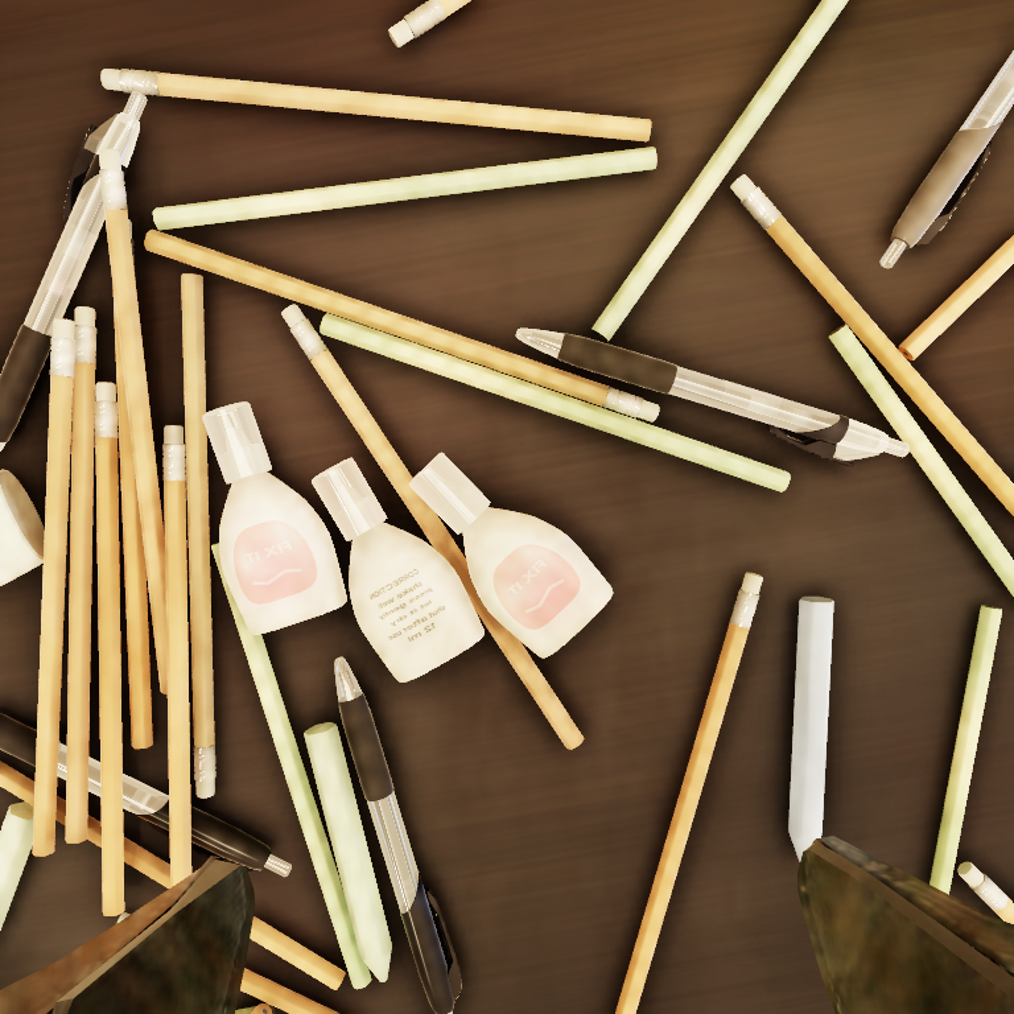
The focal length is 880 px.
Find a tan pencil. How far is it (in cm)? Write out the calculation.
Location: (128, 334)
Edges: (108, 149), (166, 649)
Span in pixels = √((166 - 108)² + (649 - 149)²) = 503 px
True span ≈ 17.0 cm
Depth = focal length × true span / span in pixels = 880 × 17.0 / 503 = 29.7 cm
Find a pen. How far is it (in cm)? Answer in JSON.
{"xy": [446, 972], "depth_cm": 32.5}
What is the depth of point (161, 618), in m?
0.310
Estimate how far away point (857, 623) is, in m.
0.323
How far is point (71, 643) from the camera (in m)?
0.305
